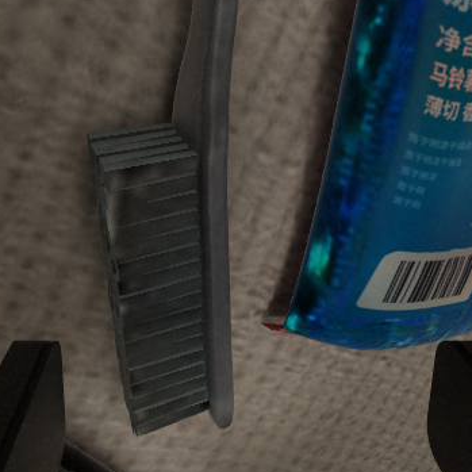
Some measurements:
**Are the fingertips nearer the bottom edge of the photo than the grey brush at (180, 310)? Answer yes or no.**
yes

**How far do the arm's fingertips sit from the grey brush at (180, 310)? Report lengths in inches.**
approximately 2.3 in

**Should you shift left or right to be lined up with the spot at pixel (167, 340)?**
left

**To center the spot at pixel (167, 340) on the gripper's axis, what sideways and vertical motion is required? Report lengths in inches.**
0.6 in left, 1.0 in down

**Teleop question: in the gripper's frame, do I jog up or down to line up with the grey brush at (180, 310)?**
down

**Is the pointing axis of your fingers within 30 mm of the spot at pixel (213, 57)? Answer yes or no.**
no

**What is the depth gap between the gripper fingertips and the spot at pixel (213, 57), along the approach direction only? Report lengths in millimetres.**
approximately 51 mm

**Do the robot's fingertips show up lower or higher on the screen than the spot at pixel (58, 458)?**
higher

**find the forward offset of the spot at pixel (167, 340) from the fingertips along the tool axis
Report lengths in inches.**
approximately 2.1 in

